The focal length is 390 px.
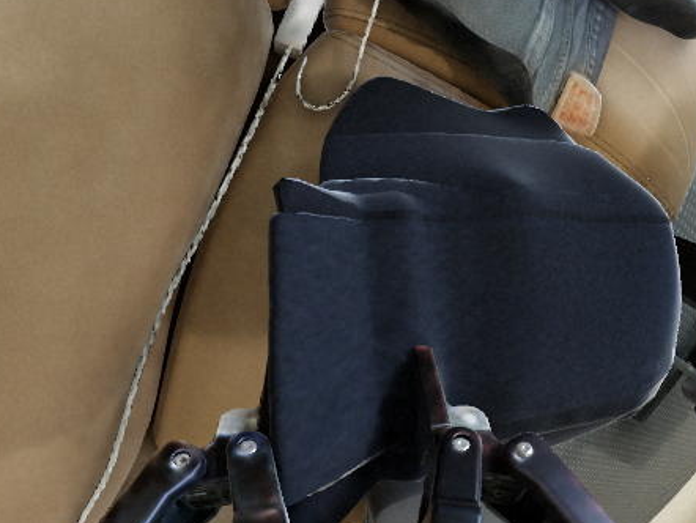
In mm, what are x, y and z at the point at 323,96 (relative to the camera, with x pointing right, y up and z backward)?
(-21, 144, -316)

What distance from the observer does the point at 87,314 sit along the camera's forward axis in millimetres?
166

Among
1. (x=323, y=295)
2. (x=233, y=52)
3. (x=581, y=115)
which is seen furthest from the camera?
(x=581, y=115)

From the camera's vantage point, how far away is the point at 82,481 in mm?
217

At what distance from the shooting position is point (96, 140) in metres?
0.13

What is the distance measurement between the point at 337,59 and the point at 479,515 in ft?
1.12

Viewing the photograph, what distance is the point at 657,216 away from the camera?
0.496 ft

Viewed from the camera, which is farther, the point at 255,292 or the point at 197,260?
the point at 197,260

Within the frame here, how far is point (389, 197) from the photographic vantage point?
0.504 feet

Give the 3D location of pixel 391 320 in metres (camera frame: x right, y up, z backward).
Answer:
(0.015, -0.021, -0.136)

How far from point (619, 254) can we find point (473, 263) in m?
0.08

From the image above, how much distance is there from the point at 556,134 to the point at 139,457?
0.60 m

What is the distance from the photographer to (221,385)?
38.9 cm

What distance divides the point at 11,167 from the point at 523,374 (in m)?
0.21

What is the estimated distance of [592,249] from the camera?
148 mm

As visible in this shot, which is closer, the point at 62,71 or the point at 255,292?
the point at 62,71

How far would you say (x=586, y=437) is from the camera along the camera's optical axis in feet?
3.45
